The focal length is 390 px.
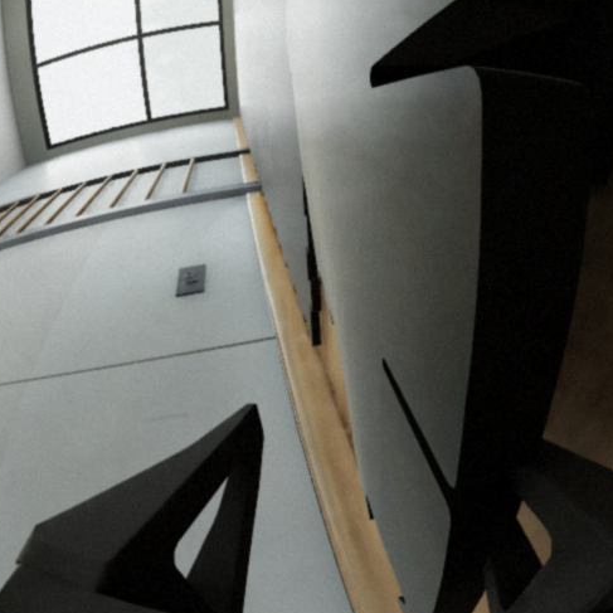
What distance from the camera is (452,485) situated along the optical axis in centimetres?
6.2

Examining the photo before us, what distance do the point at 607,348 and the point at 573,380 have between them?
0.025 m

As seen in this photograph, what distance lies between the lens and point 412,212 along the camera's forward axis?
0.064 meters

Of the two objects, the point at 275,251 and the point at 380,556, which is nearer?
the point at 380,556

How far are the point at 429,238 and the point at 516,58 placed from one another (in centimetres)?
10.5

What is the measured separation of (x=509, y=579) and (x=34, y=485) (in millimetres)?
786

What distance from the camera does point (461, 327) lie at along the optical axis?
0.050 metres

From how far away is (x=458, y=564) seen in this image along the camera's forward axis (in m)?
0.076

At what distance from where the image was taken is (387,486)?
12.8cm

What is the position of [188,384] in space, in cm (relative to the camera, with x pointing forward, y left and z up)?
(75.4, 24.3, -15.7)

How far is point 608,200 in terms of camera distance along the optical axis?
0.320 feet

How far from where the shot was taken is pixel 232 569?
0.270ft

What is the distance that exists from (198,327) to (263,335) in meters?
0.168

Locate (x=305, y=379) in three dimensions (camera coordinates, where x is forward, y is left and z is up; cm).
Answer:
(73.2, 0.3, -14.0)

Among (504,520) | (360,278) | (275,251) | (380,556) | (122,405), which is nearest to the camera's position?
(504,520)

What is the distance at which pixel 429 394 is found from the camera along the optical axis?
0.069 metres

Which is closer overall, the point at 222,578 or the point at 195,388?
the point at 222,578
